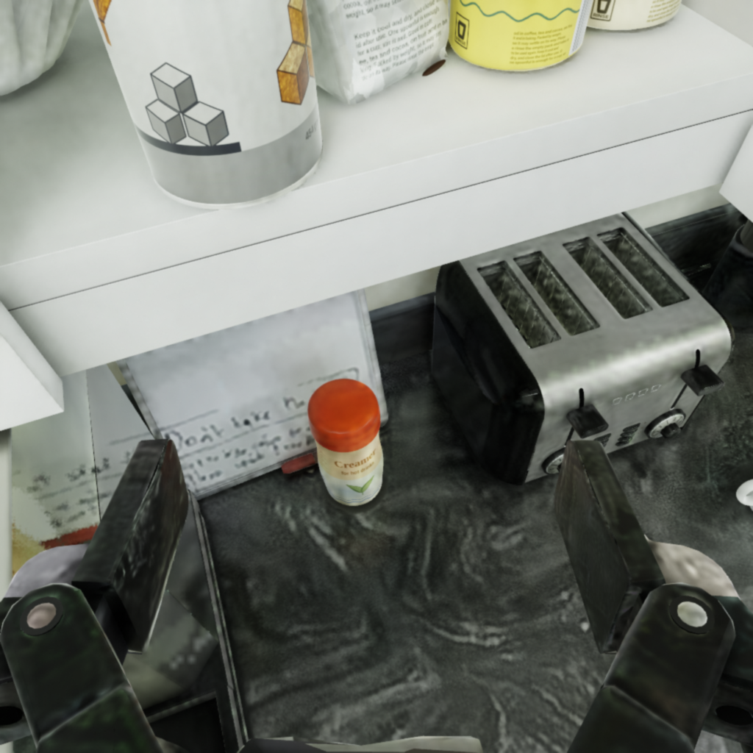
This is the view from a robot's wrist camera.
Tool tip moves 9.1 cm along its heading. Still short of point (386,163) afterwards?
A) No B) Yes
B)

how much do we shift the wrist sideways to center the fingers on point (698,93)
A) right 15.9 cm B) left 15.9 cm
A)

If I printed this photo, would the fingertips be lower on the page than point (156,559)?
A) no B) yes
A)

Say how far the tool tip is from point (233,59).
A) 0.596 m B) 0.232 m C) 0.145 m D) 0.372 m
C)

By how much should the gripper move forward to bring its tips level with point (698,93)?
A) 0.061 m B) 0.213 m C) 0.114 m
B)

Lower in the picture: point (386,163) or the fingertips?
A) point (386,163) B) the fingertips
B)

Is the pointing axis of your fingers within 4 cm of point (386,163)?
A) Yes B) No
A)

